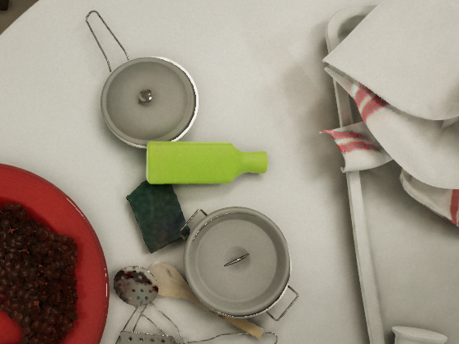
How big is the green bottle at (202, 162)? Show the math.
Actual size ≈ 12.1 cm
Endpoints: (146, 162), (267, 162)
Apparent size = 267 − 146 = 121 px
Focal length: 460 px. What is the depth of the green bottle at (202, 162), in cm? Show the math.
Depth = focal length × actual size / apparent size = 460 × 12.1 / 121 = 46.0 cm
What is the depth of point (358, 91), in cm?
42.0
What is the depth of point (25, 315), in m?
0.444
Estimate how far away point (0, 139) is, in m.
0.485
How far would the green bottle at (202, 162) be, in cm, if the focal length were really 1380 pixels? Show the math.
Depth = focal length × actual size / apparent size = 1380 × 12.1 / 121 = 138.0 cm
